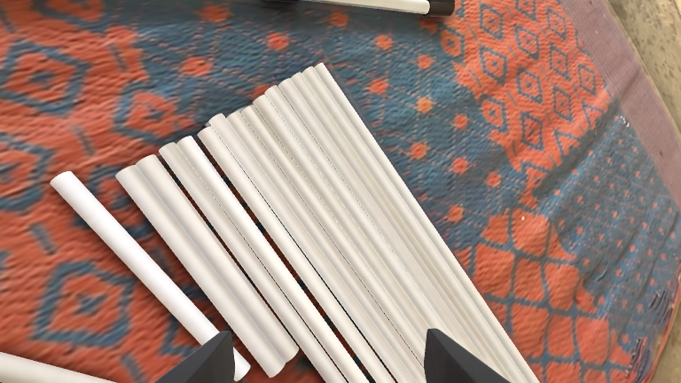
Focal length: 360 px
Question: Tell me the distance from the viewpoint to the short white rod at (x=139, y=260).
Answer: 0.237 meters

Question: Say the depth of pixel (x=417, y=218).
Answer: 0.350 meters

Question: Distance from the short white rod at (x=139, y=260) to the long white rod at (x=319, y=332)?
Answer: 0.138 meters

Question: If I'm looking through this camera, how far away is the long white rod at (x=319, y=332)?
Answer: 0.280 meters

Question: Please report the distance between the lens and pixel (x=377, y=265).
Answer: 0.316 meters

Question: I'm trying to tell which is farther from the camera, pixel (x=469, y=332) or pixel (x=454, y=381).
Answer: Pixel (x=469, y=332)

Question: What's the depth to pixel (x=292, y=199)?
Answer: 0.295 meters

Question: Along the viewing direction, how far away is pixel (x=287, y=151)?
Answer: 0.309 meters

